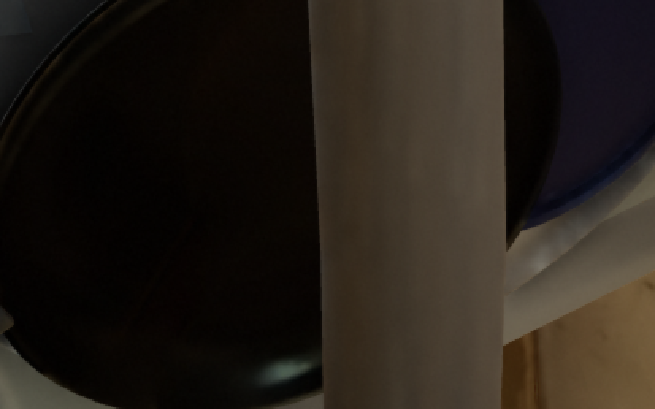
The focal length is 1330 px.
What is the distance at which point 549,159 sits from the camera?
0.48 meters

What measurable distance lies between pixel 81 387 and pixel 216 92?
0.367 feet

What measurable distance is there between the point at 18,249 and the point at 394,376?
32.7cm

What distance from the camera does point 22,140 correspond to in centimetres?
40.6

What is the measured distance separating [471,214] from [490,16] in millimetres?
17

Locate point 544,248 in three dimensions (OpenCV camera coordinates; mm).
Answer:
(94, 19, 568)

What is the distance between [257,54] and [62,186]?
75 mm

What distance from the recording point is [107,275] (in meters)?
0.46

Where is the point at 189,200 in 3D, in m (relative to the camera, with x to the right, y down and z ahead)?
(-0.047, -0.001, 0.457)

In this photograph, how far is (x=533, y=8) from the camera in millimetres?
432

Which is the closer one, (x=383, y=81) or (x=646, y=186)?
(x=383, y=81)

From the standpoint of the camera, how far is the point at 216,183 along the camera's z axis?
45.7 cm

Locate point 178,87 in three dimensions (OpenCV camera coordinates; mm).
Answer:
(-47, -37, 426)

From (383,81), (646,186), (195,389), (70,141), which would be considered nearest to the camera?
(383,81)

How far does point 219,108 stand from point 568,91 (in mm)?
151

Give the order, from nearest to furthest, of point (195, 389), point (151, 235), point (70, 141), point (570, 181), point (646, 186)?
point (70, 141) → point (151, 235) → point (195, 389) → point (570, 181) → point (646, 186)

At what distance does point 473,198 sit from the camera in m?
0.12

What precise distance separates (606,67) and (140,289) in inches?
7.83

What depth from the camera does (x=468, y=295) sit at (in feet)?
0.39

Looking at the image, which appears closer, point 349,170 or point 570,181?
point 349,170

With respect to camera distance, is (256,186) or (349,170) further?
(256,186)

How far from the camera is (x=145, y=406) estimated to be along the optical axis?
1.562 feet

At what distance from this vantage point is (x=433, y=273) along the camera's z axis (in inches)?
4.59
